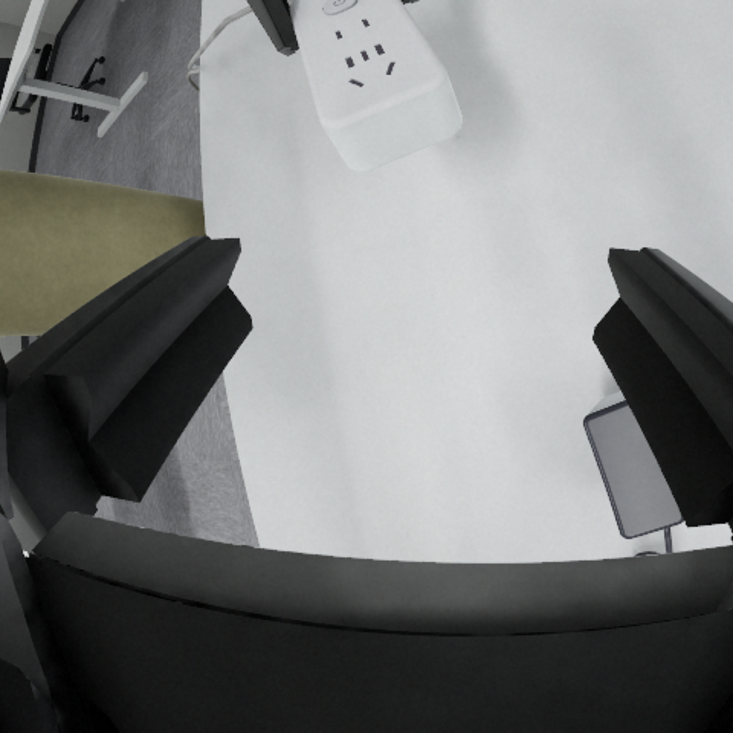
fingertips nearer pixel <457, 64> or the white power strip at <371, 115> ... the white power strip at <371, 115>
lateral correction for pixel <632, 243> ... right
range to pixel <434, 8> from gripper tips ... 27.4 cm
